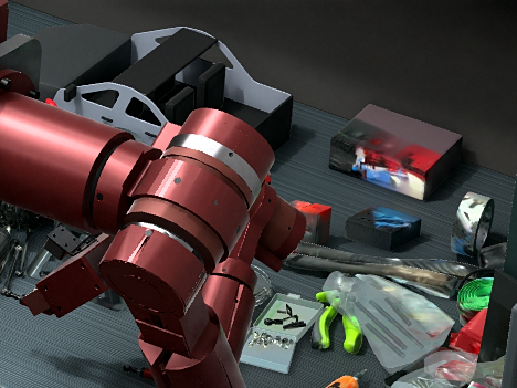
[request] Compute the depth of the carton at column 368, row 146 in camera coordinates. I need it in m. Reply in plain English.
[reply] The camera sees the carton at column 368, row 146 at a depth of 3.31 metres.
[request] For a two-finger grasp, how wide is the carton at column 368, row 146? I need it in m. Reply in plain English.
[reply] For the carton at column 368, row 146, the width is 0.15 metres.
